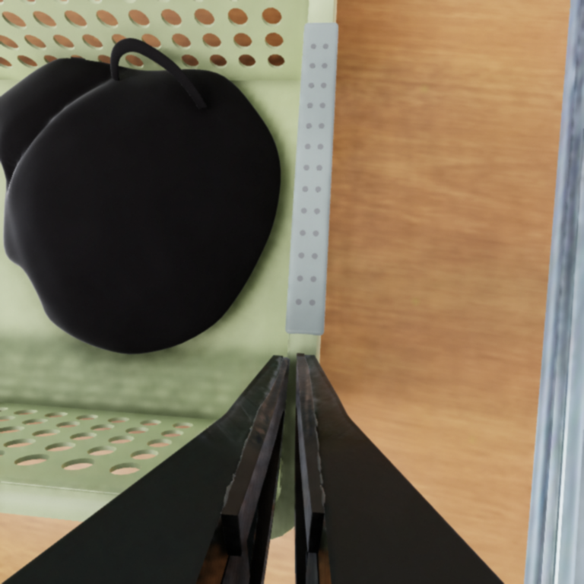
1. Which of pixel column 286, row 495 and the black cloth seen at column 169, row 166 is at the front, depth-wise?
pixel column 286, row 495
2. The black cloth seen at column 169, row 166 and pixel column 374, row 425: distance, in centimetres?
approximately 16.0 centimetres
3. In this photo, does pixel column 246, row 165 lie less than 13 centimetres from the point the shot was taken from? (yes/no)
no
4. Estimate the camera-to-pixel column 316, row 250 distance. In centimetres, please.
approximately 9.3 centimetres
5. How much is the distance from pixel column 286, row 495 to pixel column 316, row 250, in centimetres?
approximately 6.6 centimetres
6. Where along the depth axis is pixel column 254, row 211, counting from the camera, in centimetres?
approximately 16.1 centimetres
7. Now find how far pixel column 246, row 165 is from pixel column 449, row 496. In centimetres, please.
approximately 19.0 centimetres
